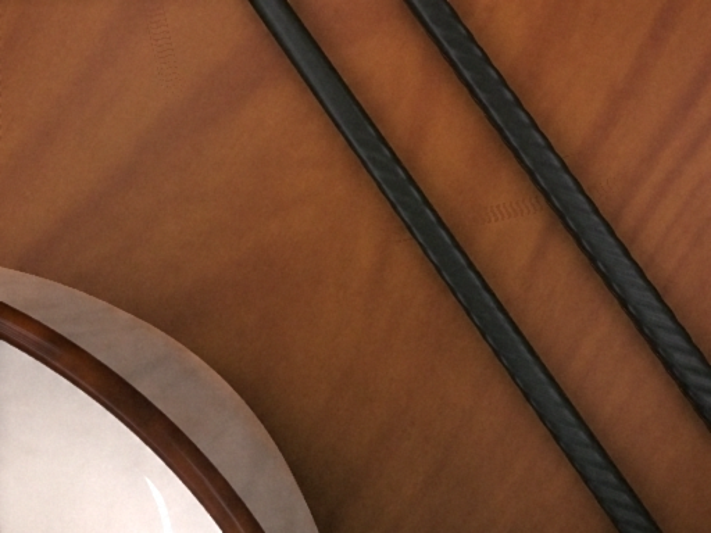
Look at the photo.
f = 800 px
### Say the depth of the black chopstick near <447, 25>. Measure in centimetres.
The depth of the black chopstick near <447, 25> is 12.5 centimetres.

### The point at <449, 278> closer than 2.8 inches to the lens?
no

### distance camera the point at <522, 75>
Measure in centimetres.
In this image, the depth of the point at <522, 75> is roughly 13.1 centimetres.

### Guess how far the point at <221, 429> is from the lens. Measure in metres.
Relative to the camera, the point at <221, 429> sits at a depth of 0.085 metres.

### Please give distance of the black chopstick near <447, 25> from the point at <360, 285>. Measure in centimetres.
A string stretched from the black chopstick near <447, 25> to the point at <360, 285> would measure 4.5 centimetres.

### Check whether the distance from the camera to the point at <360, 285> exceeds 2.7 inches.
yes

